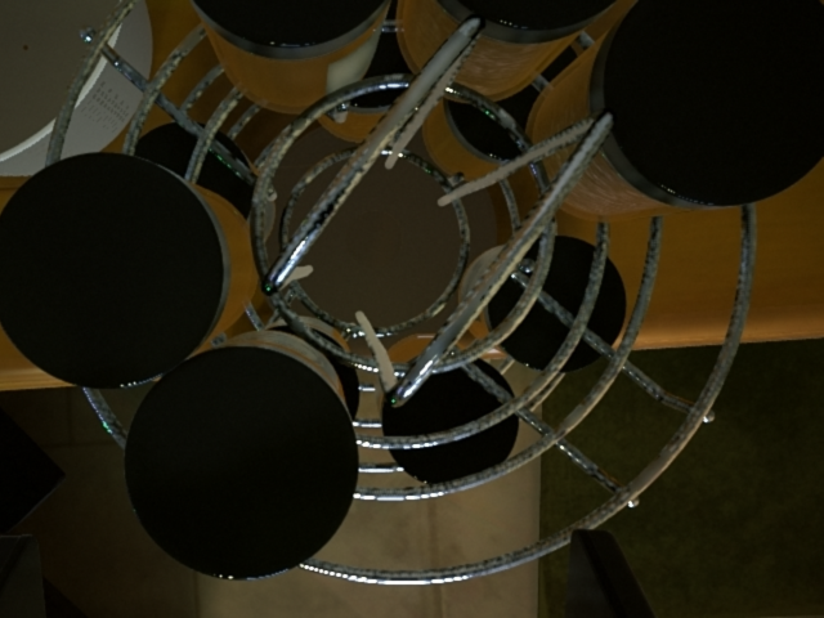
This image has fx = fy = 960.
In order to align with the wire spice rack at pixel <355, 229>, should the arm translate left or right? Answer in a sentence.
Relative to the end effector, the wire spice rack at pixel <355, 229> falls on the right.
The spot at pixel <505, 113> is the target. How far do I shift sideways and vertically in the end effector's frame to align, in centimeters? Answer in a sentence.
The in-plane displacement from the gripper axis to the spot at pixel <505, 113> amounts to 4.7 cm right and 6.4 cm up.
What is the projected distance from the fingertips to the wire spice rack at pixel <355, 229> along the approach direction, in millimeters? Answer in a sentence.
The wire spice rack at pixel <355, 229> lies ahead of the gripper tips, along the gripper axis, by 245 mm.
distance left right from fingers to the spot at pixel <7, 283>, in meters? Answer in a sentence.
Laterally, the spot at pixel <7, 283> lies away from the gripper tips by 0.055 m left.
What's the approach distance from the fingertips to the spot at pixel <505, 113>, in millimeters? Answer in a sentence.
The gripper's remaining advance to be level with the spot at pixel <505, 113> is 88 mm.
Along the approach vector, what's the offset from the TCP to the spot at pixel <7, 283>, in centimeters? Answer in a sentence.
For the fingertips to be even with the spot at pixel <7, 283>, the arm must advance 2.2 cm.
